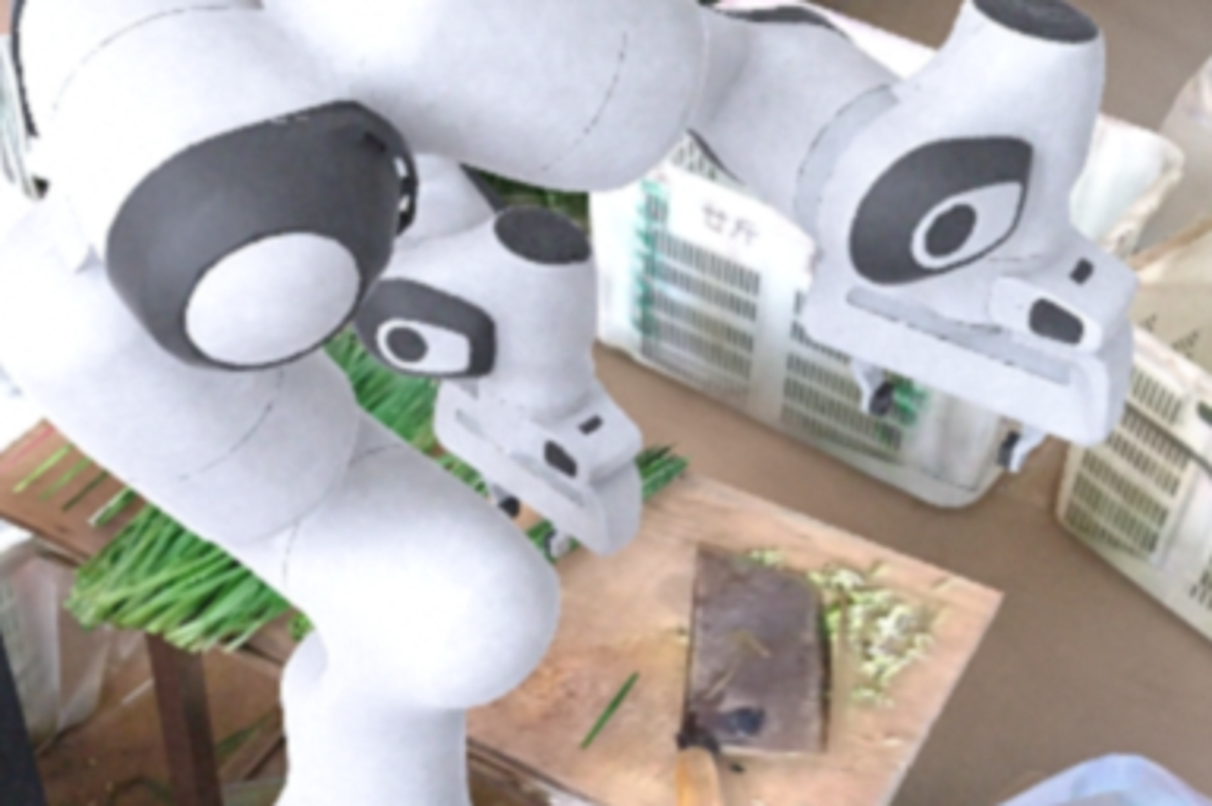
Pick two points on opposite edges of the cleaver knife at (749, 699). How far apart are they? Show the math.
True span ≈ 11.4 cm
Opposite edges: (683, 692), (831, 708)
Apparent span = sqrt((831 - 683)^2 + (708 - 692)^2) = 149 px
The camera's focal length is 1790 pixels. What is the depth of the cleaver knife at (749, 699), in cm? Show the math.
Distance = focal length * true span / apparent span = 1790 * 11.4 / 149 = 137.0 cm
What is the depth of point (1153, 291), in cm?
215.5
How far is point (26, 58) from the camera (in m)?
0.706
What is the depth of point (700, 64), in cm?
76.3
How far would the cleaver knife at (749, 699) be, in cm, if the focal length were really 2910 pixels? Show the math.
Distance = focal length * true span / apparent span = 2910 * 11.4 / 149 = 222.6 cm
